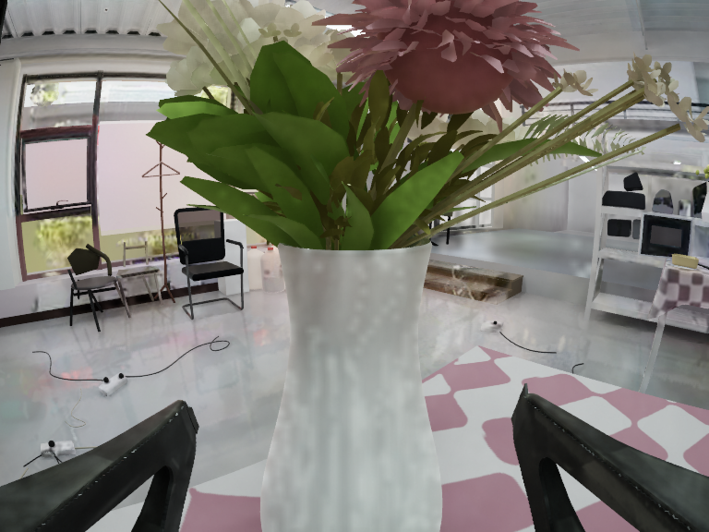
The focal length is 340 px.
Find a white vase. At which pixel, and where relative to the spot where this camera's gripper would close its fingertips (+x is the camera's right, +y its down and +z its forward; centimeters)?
[361,417], offset (0.2, 1.2, 2.9)

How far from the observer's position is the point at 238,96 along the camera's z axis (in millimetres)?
103

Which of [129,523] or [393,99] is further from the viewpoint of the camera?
[129,523]

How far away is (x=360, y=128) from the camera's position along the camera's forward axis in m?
0.142

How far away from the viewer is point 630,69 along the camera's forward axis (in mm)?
61

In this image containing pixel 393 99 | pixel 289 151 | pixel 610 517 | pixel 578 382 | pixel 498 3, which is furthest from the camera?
pixel 578 382

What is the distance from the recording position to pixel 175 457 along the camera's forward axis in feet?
0.232

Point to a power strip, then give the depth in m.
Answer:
[69, 450], 0.970 m

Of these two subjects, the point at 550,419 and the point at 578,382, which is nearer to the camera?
the point at 550,419

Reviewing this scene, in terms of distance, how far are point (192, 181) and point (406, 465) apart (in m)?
0.128

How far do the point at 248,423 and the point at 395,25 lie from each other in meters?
1.651

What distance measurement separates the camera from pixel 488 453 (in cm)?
26.8

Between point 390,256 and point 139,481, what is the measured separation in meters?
0.092

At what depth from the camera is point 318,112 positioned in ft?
0.308

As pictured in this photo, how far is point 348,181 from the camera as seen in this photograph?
10.1cm

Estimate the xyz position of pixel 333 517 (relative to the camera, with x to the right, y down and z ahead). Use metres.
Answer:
(-0.008, 0.101, 0.112)

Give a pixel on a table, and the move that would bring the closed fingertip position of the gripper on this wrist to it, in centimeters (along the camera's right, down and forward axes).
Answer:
[677, 281], offset (156.2, 3.1, 105.7)

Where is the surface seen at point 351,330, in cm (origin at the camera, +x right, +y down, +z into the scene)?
(-0.1, 2.1, 11.2)

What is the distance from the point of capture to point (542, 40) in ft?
0.281

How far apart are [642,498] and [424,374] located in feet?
6.589
